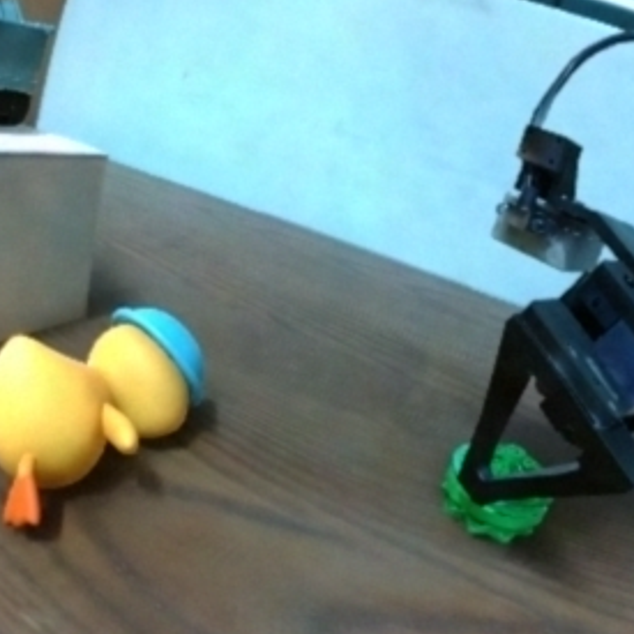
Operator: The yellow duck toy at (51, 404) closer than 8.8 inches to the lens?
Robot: Yes
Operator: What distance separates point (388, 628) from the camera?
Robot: 6.4 inches
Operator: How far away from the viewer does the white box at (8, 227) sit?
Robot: 9.4 inches
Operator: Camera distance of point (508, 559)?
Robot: 8.2 inches
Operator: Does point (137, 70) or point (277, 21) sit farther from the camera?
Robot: Point (137, 70)
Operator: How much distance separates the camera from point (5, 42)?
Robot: 9.1 inches
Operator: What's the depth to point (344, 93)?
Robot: 26.9 inches
